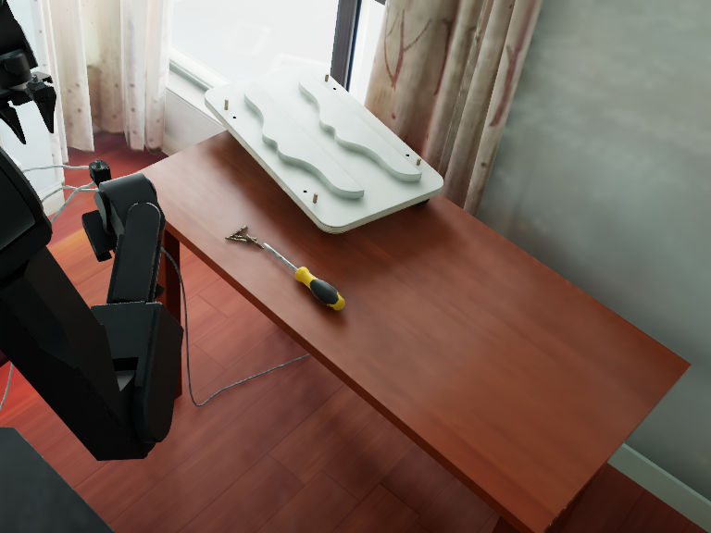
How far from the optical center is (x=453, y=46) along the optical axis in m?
1.83

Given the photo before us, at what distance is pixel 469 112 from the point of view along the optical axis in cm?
186.9

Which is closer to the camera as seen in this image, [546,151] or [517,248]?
[517,248]

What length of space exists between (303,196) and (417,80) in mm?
464

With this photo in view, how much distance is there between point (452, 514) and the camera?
6.719 ft

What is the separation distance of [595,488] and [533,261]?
0.77 m

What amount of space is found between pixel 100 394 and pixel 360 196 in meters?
0.80

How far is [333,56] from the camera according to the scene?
224.7cm

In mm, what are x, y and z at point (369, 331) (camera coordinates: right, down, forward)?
(25, 113, 1501)

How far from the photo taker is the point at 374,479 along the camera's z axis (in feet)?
6.85

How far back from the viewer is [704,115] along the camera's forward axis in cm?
160.1

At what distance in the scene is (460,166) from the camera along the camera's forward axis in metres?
1.97

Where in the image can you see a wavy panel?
[278,130]

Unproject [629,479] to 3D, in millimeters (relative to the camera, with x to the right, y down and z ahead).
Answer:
(692, 539, 2184)

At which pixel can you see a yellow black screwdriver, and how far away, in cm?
(324,289), 151.4 cm

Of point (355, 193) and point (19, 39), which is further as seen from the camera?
point (355, 193)

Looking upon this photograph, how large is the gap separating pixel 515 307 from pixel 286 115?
604 mm

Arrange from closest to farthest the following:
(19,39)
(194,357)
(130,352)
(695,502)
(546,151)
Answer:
(130,352) < (19,39) < (546,151) < (695,502) < (194,357)

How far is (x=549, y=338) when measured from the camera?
1546mm
